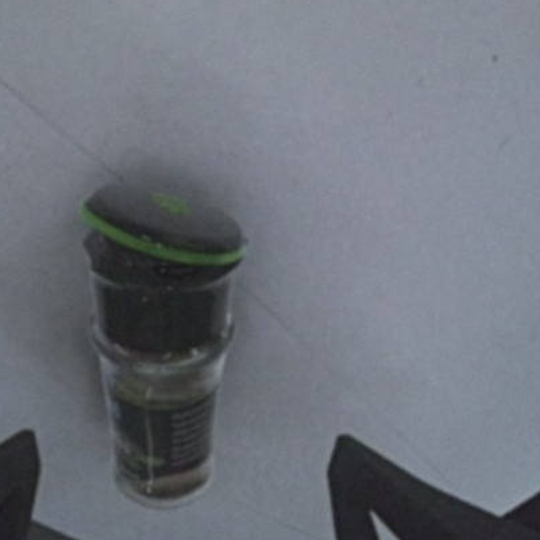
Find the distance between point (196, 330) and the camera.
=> 10.6 centimetres
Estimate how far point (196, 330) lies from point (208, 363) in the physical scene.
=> 1.1 centimetres
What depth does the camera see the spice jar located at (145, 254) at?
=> 9.8 centimetres
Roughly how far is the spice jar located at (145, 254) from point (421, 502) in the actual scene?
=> 7.7 centimetres
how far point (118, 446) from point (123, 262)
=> 7.1 centimetres
